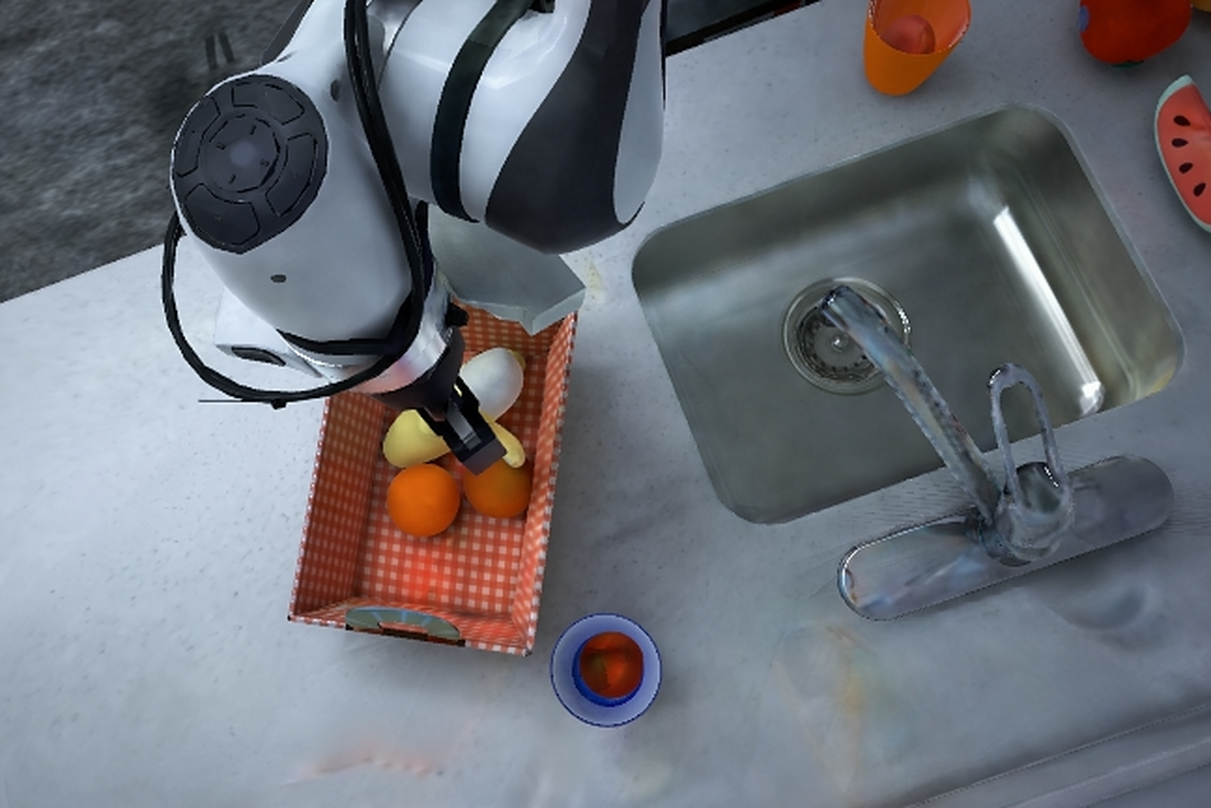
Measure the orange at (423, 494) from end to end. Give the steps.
Real size: about 5.7 cm
Opposite edges: (423, 463), (423, 536)
Apparent size = 536 - 463 = 73 px
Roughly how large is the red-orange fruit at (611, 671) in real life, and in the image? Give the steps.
Real size: about 4.5 cm
Opposite edges: (611, 632), (611, 697)
Apparent size = 697 - 632 = 65 px
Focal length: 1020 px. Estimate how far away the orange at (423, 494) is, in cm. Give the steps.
Depth = focal length * real size / apparent size = 1020 * 5.7 / 73 = 79.6 cm
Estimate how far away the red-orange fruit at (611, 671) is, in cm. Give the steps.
Depth = focal length * real size / apparent size = 1020 * 4.5 / 65 = 70.6 cm
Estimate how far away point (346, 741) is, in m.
0.782
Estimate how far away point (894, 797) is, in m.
0.728
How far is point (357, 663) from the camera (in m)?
0.796
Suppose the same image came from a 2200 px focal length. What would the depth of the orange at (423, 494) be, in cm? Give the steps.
Depth = focal length * real size / apparent size = 2200 * 5.7 / 73 = 171.8 cm
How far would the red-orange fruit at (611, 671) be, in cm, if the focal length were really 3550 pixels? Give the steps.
Depth = focal length * real size / apparent size = 3550 * 4.5 / 65 = 245.8 cm
